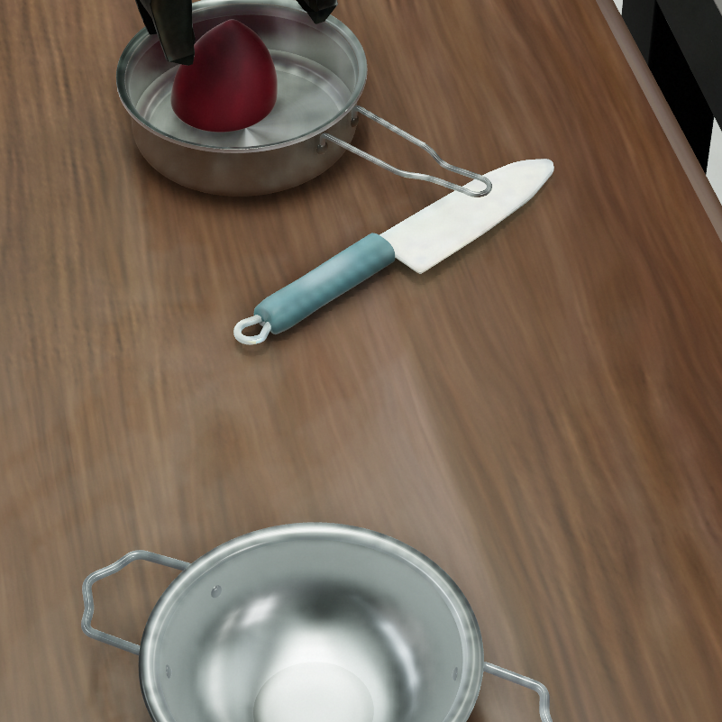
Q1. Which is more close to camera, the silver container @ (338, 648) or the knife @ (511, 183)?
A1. silver container

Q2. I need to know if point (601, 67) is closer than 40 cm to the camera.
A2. no

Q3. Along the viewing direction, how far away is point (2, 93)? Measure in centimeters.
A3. 83.9

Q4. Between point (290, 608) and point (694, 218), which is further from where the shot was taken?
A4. point (694, 218)

